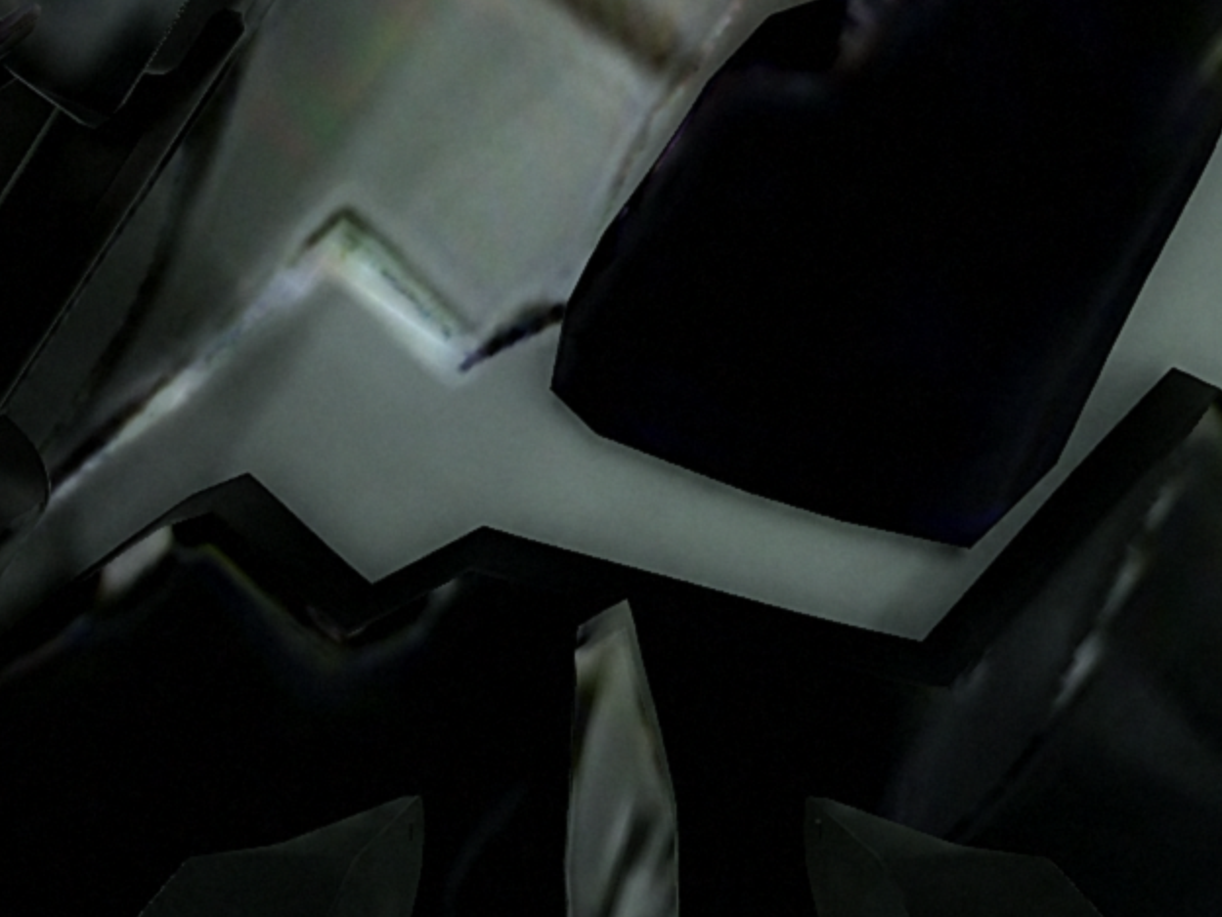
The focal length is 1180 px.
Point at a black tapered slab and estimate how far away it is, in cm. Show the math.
Position in the image: (923, 370)
Endpoints: (758, 26), (1170, 233)
Size in the image = sqrt((1170 - 758)^2 + (233 - 26)^2) = 461 px
Actual size: about 4.8 cm
Distance = focal length * actual size / size in the image = 1180 * 4.8 / 461 = 12.3 cm
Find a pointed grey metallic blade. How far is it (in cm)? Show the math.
Position in the image: (636, 906)
Endpoints: (569, 786), (672, 784)
Size in the image = sqrt((672 - 569)^2 + (786 - 784)^2) = 103 px
Actual size: about 1.0 cm
Distance = focal length * actual size / size in the image = 1180 * 1.0 / 103 = 11.5 cm
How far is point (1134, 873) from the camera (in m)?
0.12
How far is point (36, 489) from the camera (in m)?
0.12
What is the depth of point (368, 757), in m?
0.12
